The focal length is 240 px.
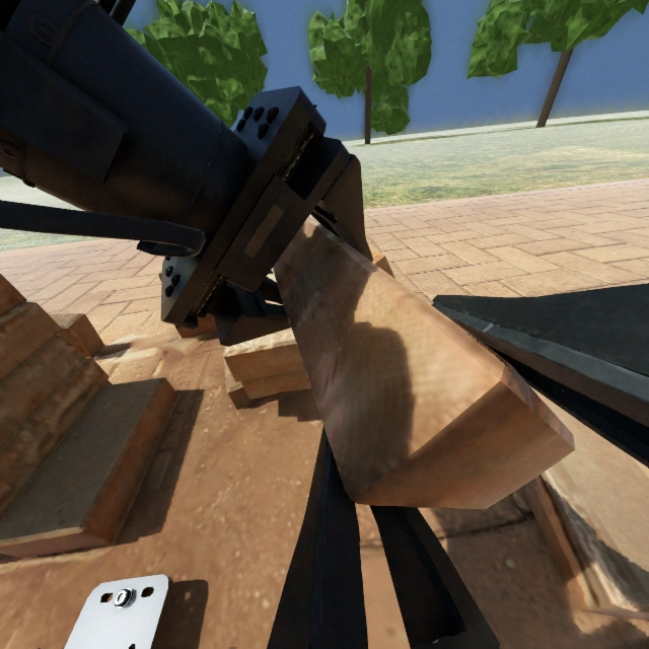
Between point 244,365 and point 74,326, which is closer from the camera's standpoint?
point 244,365

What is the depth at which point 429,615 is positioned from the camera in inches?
2.41

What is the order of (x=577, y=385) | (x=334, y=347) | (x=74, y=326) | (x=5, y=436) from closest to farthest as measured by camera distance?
(x=577, y=385) → (x=334, y=347) → (x=5, y=436) → (x=74, y=326)

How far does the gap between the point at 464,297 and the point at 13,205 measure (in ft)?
0.341

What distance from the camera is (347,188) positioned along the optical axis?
9.9cm

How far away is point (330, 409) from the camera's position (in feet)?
0.252

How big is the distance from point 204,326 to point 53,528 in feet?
1.189

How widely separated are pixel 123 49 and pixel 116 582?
36.5 centimetres

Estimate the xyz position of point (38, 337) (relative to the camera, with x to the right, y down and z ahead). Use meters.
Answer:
(-0.366, 0.016, 0.305)

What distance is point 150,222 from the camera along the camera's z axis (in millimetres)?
61

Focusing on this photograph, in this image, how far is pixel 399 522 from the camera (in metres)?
0.071

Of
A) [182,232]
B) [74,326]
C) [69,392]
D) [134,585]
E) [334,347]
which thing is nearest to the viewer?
[182,232]

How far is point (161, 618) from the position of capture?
0.650 feet

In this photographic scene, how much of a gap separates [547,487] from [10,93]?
1.317ft

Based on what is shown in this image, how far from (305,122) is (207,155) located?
35 millimetres

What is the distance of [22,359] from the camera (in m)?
0.286

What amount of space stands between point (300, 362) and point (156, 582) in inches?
9.20

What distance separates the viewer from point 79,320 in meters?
0.490

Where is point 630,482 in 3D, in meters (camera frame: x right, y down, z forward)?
(0.292, 0.151, 0.229)

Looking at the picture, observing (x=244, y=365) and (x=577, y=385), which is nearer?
(x=577, y=385)

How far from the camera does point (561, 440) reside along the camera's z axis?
8.2 centimetres

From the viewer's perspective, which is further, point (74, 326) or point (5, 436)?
point (74, 326)

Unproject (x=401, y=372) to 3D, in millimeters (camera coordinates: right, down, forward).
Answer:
(20, 13, 63)
